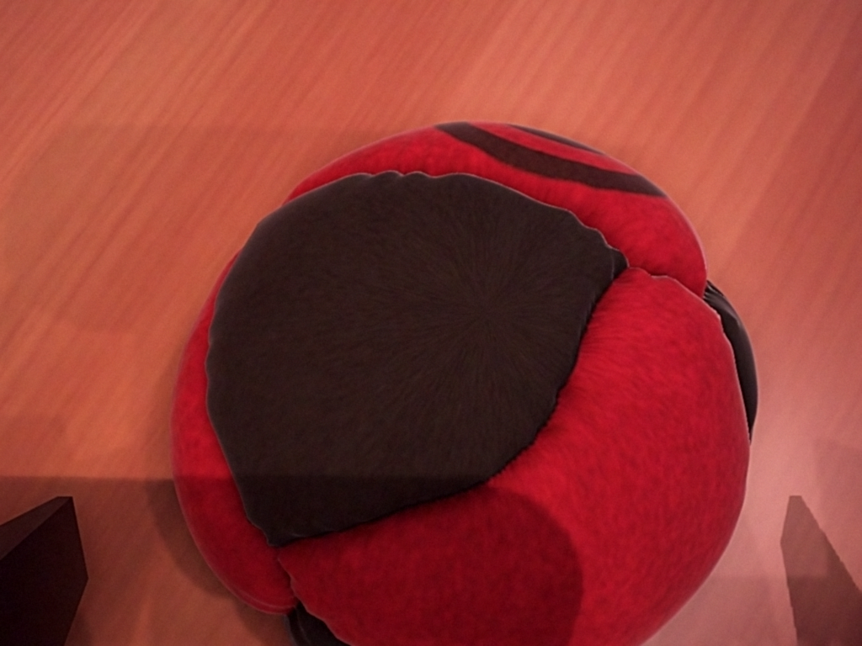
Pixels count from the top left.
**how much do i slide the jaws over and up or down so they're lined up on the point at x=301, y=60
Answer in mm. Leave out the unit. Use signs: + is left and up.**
[28, 45]

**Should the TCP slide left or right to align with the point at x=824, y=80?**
right

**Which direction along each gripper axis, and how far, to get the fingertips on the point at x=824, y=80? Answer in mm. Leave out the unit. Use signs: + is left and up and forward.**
[-52, 42, 59]

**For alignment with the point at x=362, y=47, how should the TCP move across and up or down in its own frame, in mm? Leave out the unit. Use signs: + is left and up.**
[19, 47]

